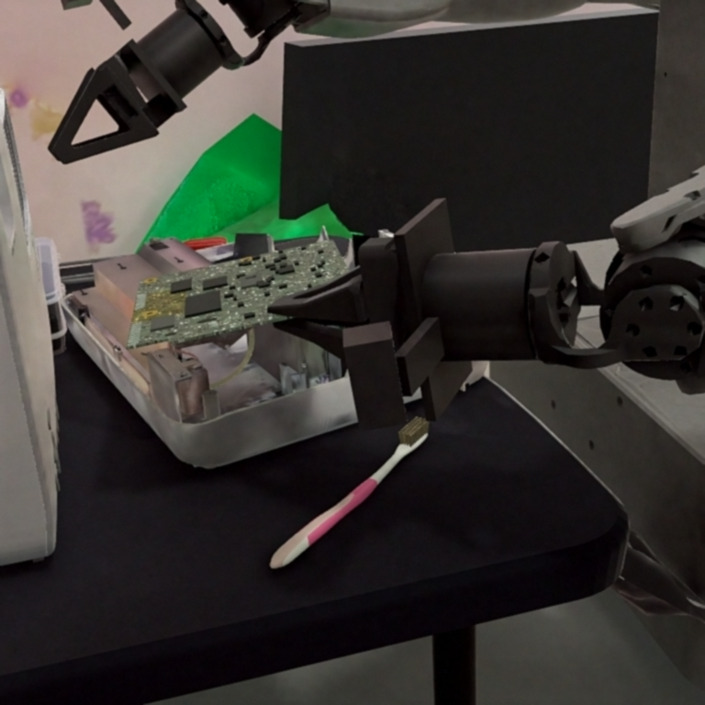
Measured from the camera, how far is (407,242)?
0.51m

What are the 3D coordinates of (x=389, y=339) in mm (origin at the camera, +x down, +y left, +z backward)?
(-6, -16, -456)

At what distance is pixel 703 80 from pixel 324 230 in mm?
358

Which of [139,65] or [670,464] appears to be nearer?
[670,464]

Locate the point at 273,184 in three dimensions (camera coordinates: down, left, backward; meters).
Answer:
(-0.259, 0.123, -1.595)

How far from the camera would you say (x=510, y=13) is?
93.9 centimetres

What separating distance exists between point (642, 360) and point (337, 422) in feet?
0.92

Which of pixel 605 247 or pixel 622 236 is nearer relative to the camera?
pixel 622 236

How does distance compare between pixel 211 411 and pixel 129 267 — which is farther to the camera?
pixel 129 267

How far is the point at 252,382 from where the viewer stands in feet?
2.61

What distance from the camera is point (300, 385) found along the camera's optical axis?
752 mm

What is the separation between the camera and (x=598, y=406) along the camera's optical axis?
85.5 centimetres

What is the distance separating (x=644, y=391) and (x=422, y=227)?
350mm

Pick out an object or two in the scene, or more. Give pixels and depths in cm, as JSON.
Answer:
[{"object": "green circuit board", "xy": [176, 321], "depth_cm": 60.1}, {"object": "pink toothbrush", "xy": [408, 440], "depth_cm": 68.5}]

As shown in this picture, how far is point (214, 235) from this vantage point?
157.7cm

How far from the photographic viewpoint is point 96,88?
0.80 metres

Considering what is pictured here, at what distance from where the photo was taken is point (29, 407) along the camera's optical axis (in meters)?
0.54

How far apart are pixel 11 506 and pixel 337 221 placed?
854 millimetres
